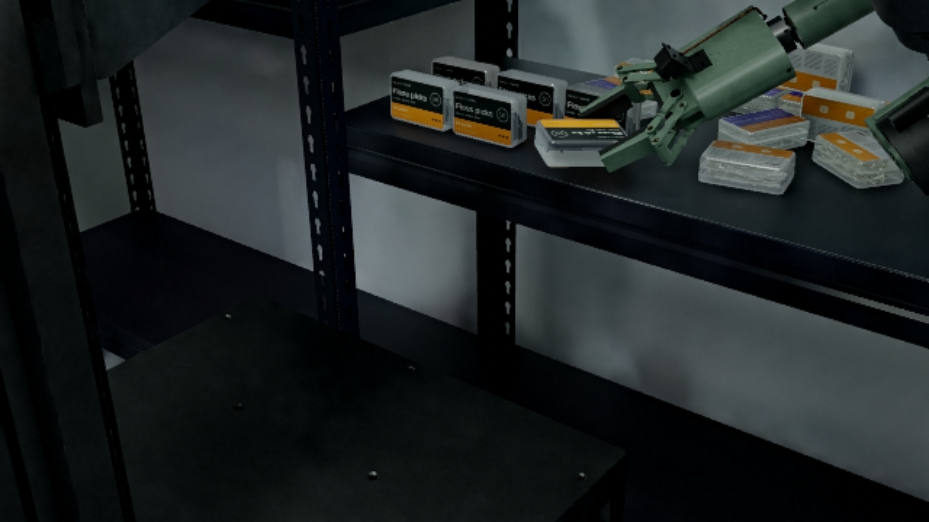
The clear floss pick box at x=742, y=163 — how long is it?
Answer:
9.5 cm.
